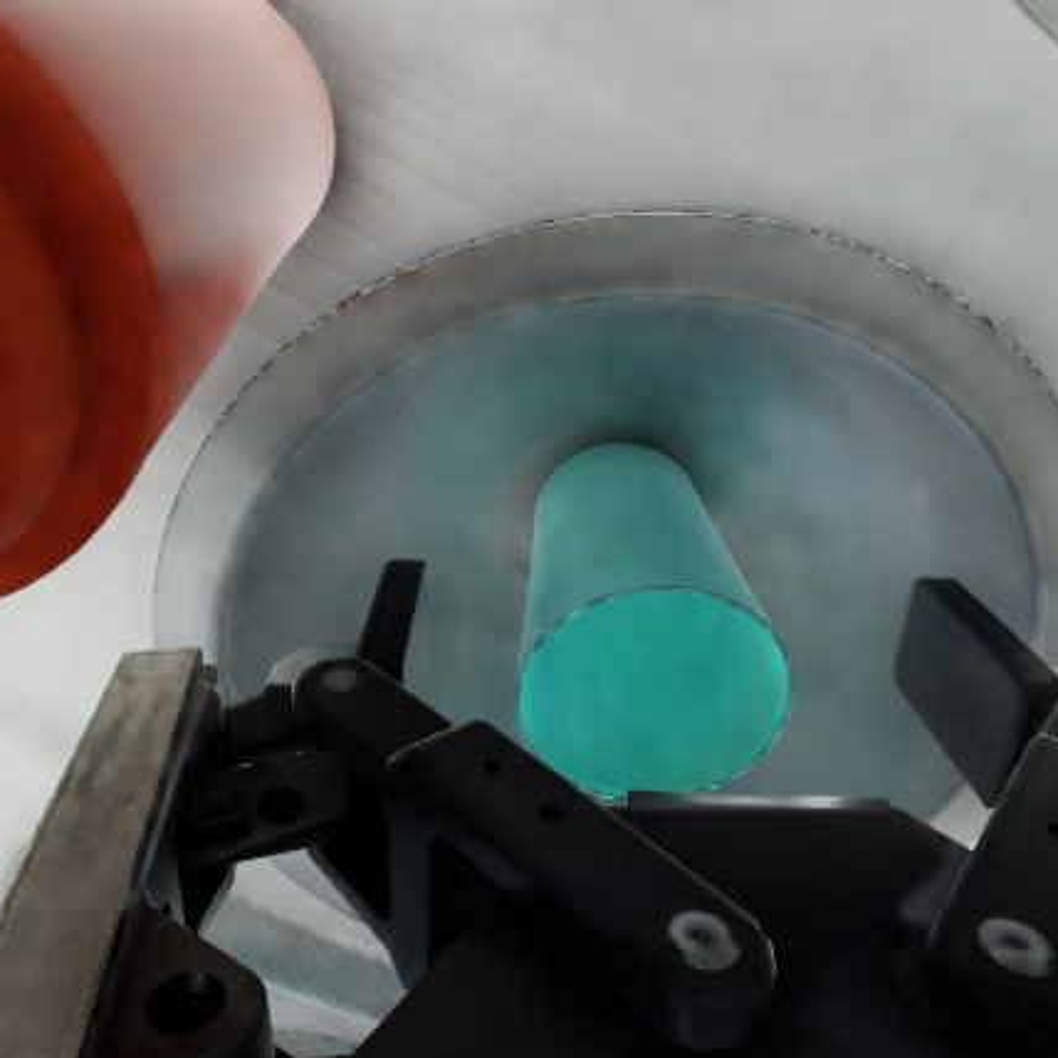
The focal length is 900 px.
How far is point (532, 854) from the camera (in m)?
0.081
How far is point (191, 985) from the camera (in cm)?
7.2
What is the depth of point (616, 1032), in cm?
7.1
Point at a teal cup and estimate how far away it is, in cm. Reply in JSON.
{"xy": [619, 614], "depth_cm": 21.2}
